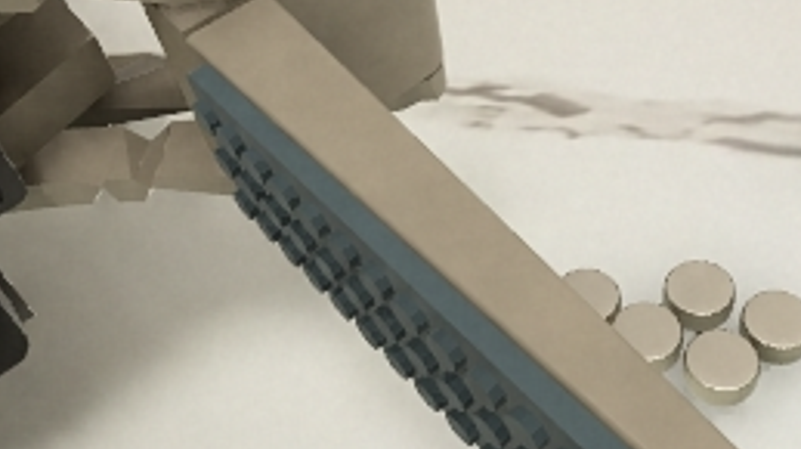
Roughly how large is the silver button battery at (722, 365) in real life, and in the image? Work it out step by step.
Actual span ≈ 1.2 cm
Opposite edges: (722, 328), (722, 405)
Span in the image = 405 − 328 = 77 px
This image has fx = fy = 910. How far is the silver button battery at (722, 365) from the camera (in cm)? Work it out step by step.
Distance from the camera = focal length × actual span / span in the image = 910 × 1.2 / 77 = 14.2 cm
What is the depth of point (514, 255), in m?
0.062
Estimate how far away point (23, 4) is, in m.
0.081
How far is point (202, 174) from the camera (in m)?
0.099
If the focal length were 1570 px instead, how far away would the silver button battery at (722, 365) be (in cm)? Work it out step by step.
Distance from the camera = focal length × actual span / span in the image = 1570 × 1.2 / 77 = 24.5 cm
